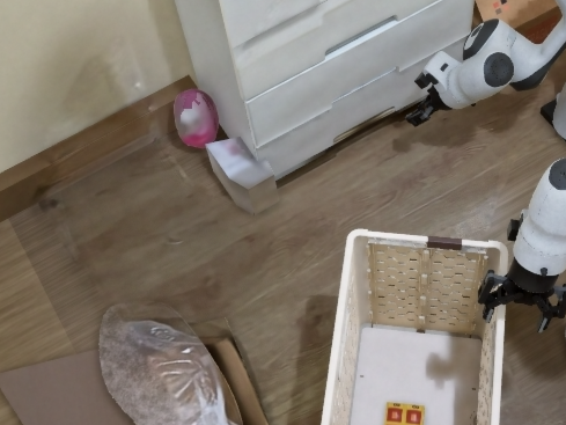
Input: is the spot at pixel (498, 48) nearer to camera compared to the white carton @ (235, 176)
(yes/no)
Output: Yes
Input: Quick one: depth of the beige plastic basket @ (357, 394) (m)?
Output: 2.13m
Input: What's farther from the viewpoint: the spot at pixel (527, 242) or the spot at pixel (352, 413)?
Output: The spot at pixel (352, 413)
